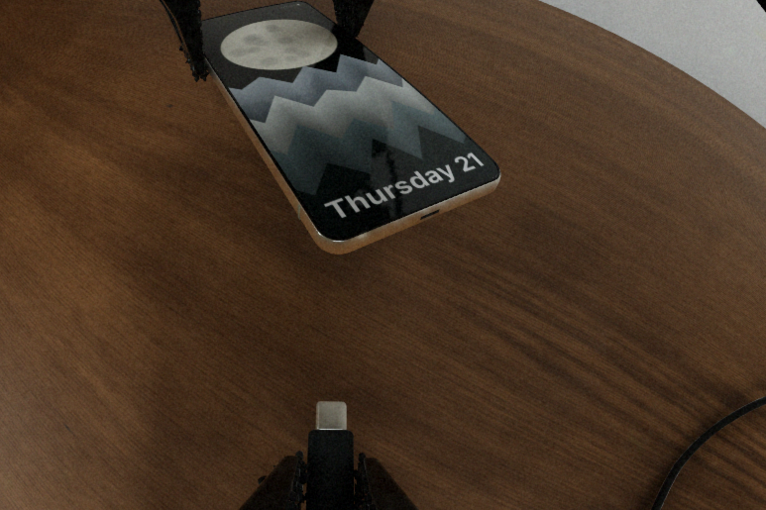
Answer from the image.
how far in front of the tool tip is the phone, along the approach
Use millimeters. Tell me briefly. 80 mm more.
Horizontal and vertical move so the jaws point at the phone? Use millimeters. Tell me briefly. Move 0 mm right and 80 mm up.
